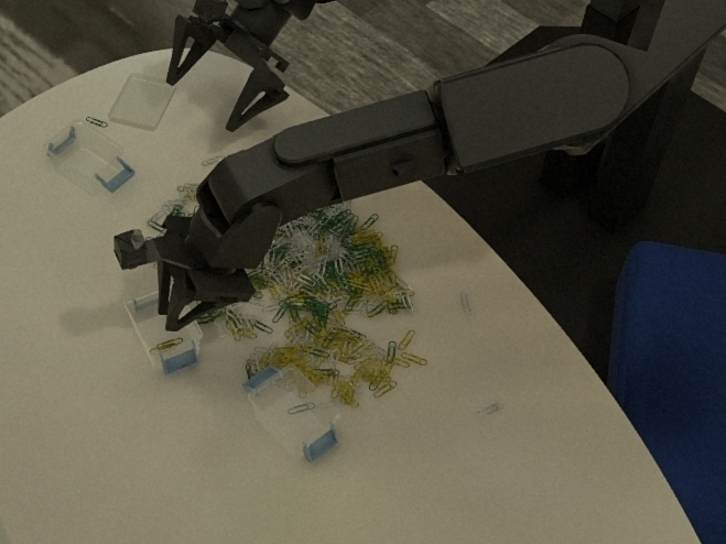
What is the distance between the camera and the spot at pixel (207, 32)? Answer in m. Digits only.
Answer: 1.39
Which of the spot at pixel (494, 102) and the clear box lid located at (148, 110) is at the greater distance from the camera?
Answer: clear box lid located at (148, 110)
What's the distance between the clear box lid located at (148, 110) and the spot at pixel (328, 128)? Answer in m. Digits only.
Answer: 0.42
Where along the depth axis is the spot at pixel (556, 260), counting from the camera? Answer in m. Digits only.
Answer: 1.79
